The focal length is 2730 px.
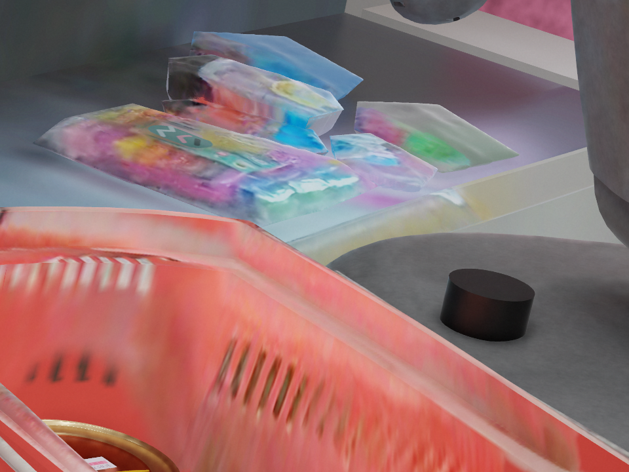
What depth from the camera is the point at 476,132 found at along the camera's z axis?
257.1 centimetres

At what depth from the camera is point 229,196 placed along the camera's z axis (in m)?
2.19

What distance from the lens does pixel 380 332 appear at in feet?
5.57

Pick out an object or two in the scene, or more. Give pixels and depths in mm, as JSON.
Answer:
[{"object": "large colourful bag", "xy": [211, 158], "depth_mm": 2242}]

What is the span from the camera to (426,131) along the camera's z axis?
252.4 centimetres

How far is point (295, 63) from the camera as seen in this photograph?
262.8cm

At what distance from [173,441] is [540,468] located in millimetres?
328

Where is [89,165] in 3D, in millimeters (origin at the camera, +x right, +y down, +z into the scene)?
(-184, -58, 2233)

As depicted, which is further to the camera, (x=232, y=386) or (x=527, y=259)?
(x=527, y=259)

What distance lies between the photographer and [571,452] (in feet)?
5.14

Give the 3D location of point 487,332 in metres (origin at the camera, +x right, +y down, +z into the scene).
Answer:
(0.117, 0.065, 1.841)

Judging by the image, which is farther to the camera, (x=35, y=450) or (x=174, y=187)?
(x=174, y=187)

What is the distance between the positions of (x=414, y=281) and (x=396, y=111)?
658 millimetres

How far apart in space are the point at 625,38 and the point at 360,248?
333 millimetres

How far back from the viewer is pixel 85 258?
176.1cm

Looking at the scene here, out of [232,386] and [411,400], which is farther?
[232,386]

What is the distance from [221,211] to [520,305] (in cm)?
40.4

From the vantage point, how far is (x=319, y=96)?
243.7cm
